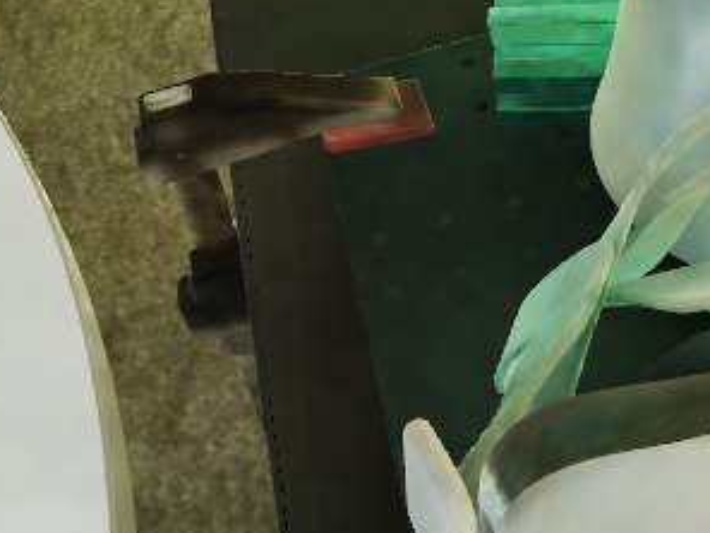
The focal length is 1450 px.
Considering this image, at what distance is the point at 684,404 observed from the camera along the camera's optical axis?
256mm

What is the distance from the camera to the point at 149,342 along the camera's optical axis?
4.965 ft

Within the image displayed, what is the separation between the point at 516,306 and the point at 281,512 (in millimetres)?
109

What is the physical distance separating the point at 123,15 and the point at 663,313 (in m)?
1.47

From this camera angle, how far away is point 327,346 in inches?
20.92

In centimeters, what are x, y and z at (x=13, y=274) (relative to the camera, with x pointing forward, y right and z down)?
(61.2, -14.7, 0.3)

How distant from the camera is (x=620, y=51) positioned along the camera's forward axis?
44.9 centimetres

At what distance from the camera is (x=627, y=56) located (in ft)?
1.45

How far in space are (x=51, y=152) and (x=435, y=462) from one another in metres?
1.48

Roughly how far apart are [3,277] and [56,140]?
1.16 m

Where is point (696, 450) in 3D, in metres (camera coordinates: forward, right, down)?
(0.239, 0.055, 0.030)

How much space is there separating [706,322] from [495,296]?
7.2 cm

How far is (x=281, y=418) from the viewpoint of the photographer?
0.52m

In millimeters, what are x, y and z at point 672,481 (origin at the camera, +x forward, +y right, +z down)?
(234, 50, 34)

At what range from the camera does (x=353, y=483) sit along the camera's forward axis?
49.2 centimetres

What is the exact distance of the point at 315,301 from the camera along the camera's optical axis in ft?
1.79

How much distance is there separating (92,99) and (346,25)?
3.877ft

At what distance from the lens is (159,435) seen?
1.43 metres
